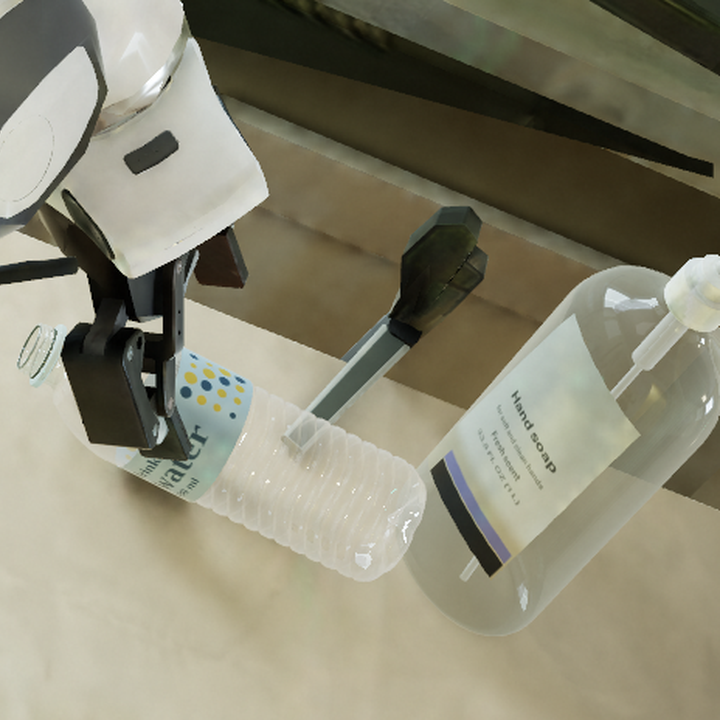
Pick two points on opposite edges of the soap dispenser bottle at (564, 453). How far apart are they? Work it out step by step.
Physical span ≈ 8.9 cm
Endpoints: (490, 384), (632, 516)
Span in the image = √((632 - 490)² + (516 - 384)²) = 194 px
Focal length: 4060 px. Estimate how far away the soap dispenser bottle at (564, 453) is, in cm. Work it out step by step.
Depth = focal length × physical span / span in the image = 4060 × 8.9 / 194 = 186.3 cm
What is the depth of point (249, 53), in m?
2.320
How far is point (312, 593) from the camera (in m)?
1.867
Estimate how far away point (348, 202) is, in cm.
237.9
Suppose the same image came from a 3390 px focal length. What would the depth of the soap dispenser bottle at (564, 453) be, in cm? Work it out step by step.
Depth = focal length × physical span / span in the image = 3390 × 8.9 / 194 = 155.5 cm
